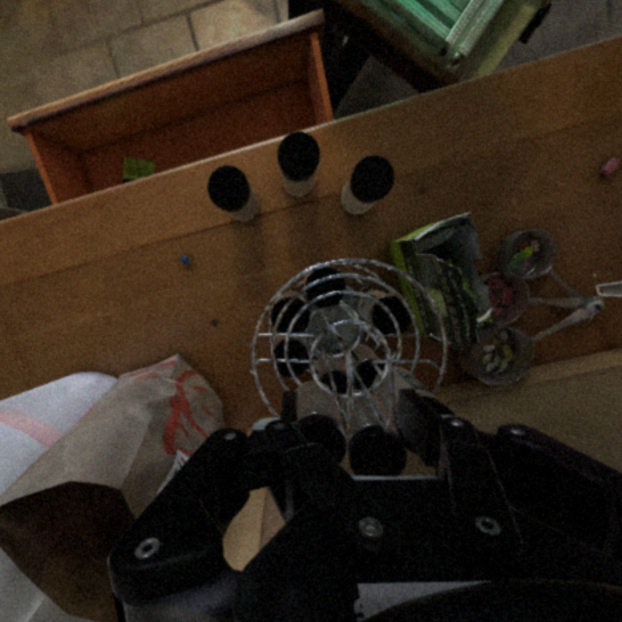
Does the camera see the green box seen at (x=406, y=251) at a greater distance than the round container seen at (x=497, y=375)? No
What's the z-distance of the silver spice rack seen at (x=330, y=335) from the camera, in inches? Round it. Its depth is about 18 in.
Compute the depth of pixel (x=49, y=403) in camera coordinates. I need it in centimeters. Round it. About 33 cm from the camera.
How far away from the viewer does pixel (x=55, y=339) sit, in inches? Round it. Somewhere near 17 in.
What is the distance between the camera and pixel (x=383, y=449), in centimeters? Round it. It's about 23 cm away.
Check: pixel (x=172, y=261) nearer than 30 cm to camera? No
